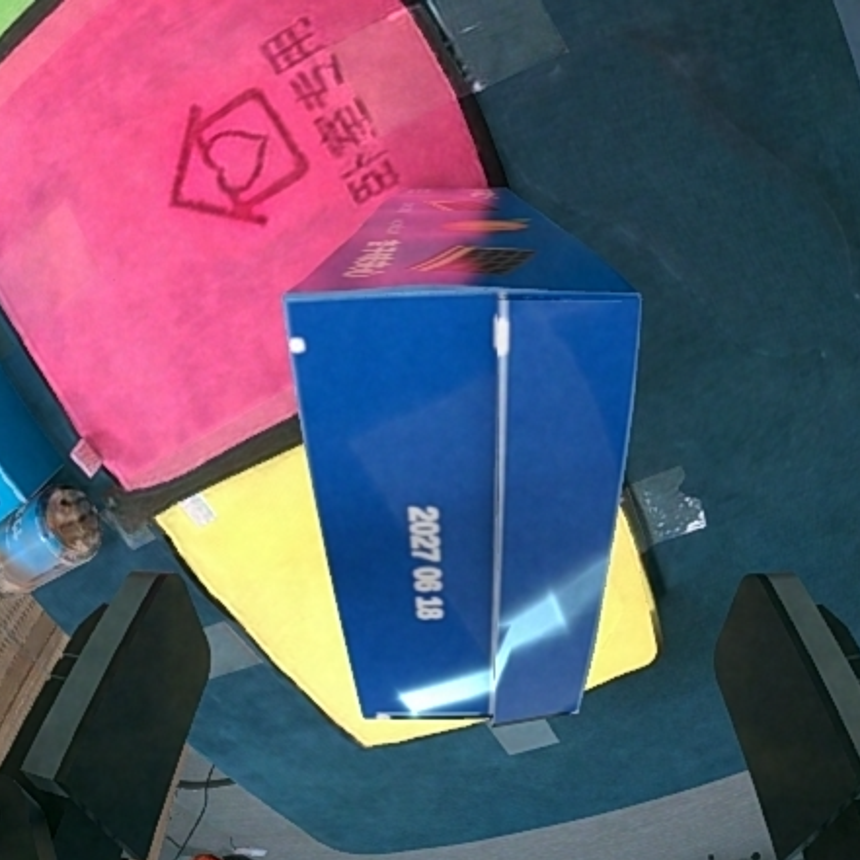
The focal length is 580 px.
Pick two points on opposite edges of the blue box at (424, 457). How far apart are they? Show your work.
Physical size ≈ 5.1 cm
Edges: (306, 457), (625, 457)
Size in the image = 625 - 306 = 319 px
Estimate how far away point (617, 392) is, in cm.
8.6
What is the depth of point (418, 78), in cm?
23.1
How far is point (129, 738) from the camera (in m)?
0.059
